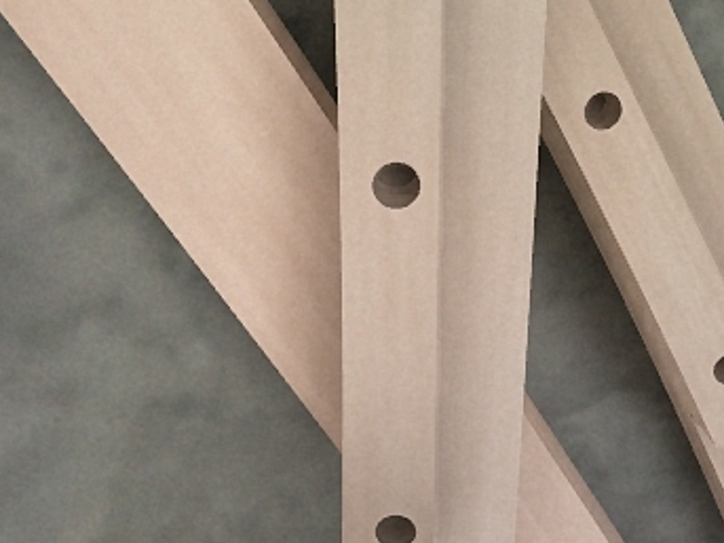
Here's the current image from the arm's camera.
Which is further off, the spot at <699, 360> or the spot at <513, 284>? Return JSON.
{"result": "spot at <699, 360>"}
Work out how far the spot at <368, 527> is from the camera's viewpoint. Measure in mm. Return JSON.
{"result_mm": 199}
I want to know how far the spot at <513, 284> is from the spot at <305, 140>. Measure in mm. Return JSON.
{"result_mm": 63}
